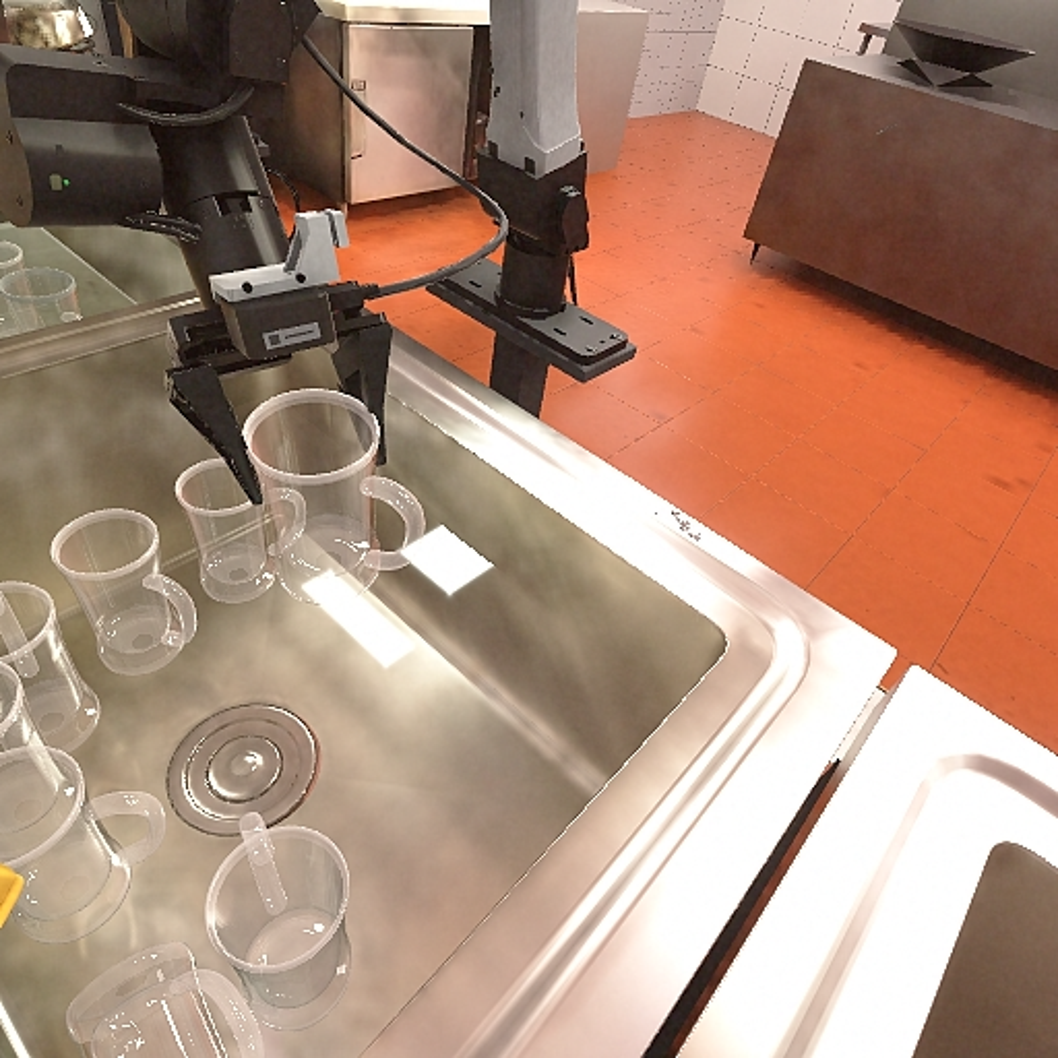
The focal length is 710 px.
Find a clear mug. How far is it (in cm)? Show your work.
Location: (329, 430)
Opposite edges: (311, 388), (361, 592)
Size in pixels = √((361 − 311)² + (592 − 388)²) = 210 px
Actual size ≈ 13.6 cm
Distance = focal length × actual size ÷ size in pixels = 710 × 13.6 ÷ 210 = 46.0 cm
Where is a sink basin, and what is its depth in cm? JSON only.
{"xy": [501, 521], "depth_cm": 54.7}
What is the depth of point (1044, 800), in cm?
38.2
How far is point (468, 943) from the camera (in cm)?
29.5
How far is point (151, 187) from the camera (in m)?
0.347
